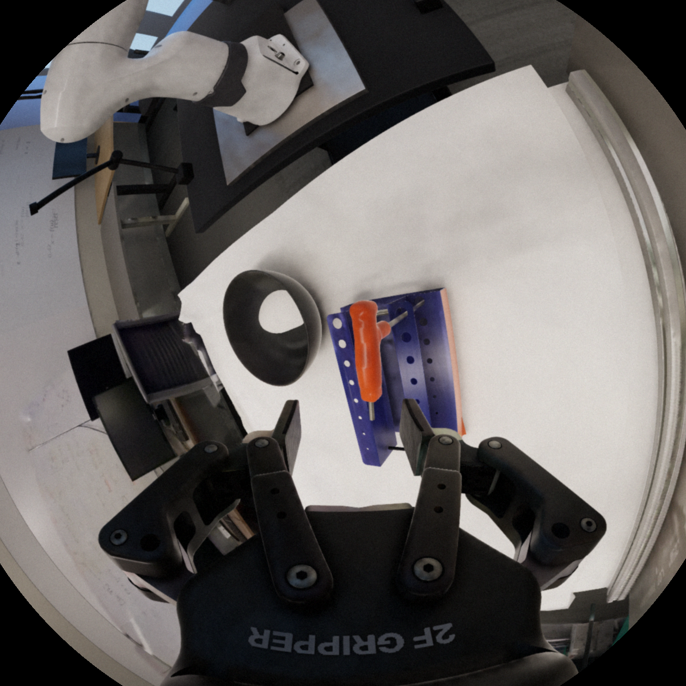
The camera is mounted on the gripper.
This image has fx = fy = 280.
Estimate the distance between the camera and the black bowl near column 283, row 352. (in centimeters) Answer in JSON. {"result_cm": 44.2}
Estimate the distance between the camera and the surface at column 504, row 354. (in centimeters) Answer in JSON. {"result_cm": 27.4}
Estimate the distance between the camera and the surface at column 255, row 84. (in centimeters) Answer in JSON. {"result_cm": 28.5}
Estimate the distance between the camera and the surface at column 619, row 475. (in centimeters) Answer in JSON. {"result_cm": 21.6}
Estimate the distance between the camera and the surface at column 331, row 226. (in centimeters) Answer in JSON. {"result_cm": 33.9}
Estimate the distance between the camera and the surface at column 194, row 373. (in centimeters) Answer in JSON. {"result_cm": 120.0}
